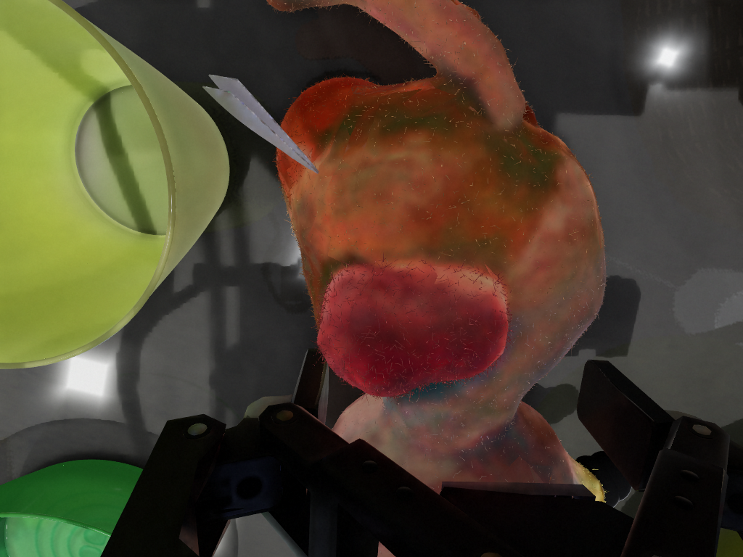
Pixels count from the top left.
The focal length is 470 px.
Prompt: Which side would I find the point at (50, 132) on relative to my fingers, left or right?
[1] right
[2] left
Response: 2

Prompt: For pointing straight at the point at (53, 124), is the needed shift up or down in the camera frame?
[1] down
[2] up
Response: 2

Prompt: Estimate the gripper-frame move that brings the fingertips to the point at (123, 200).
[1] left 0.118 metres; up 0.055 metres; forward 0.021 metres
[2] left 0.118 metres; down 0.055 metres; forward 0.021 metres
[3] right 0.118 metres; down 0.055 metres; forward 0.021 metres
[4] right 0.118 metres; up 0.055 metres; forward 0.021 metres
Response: 1

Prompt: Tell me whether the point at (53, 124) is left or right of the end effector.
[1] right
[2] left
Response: 2

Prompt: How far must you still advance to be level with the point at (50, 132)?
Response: 0.010 metres

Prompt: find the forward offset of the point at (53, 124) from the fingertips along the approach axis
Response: 0.011 metres

